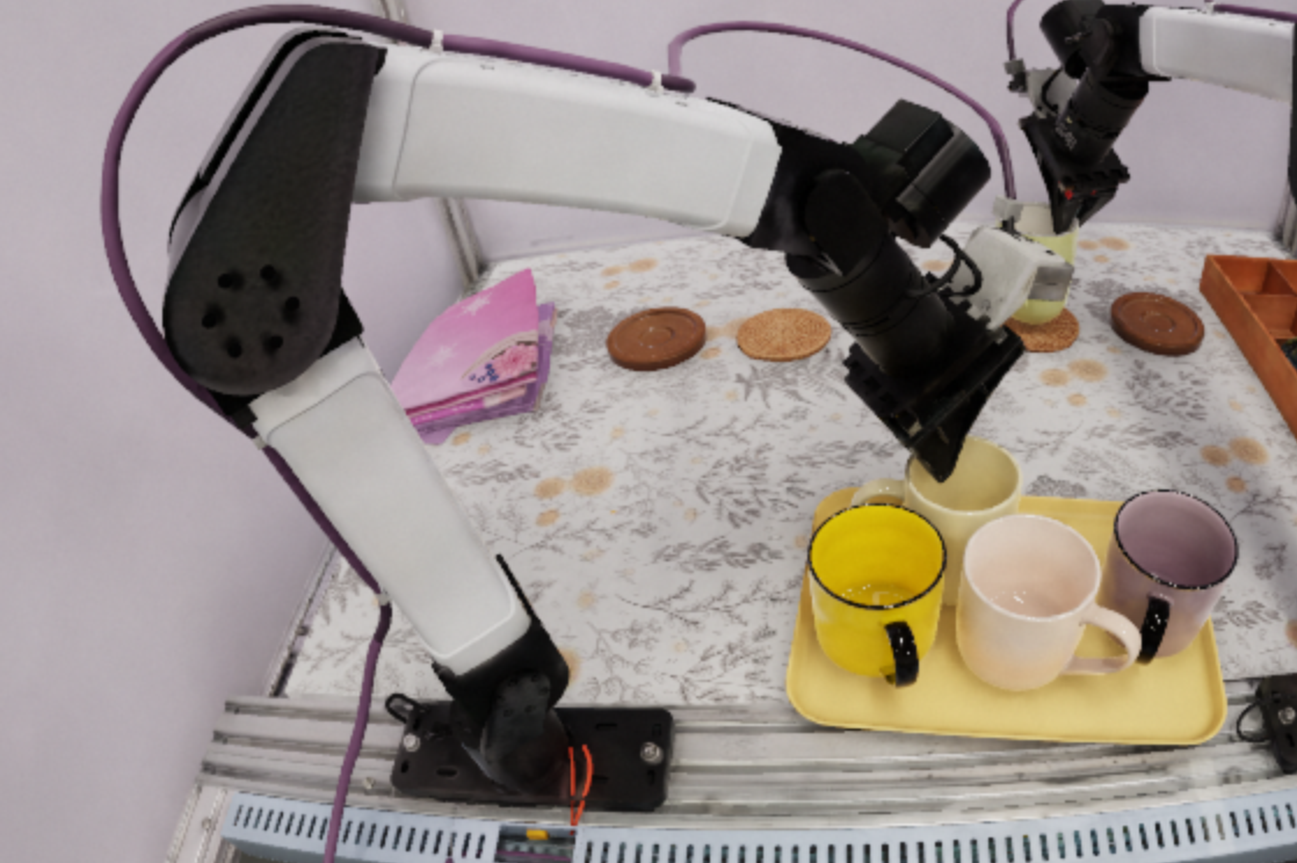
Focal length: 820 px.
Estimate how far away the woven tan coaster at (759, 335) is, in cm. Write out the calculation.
Actual span ~ 9.8 cm
Edges: (737, 335), (830, 335)
Apparent span = 830 - 737 = 93 px
Distance from the camera = focal length * actual span / apparent span = 820 * 9.8 / 93 = 86.4 cm
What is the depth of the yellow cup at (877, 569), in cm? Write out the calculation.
Actual span ~ 11.6 cm
Edges: (877, 503), (877, 676)
Apparent span = 676 - 503 = 173 px
Distance from the camera = focal length * actual span / apparent span = 820 * 11.6 / 173 = 55.0 cm
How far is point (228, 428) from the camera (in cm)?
62.6
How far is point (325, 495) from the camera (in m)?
0.312
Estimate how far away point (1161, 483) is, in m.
0.644
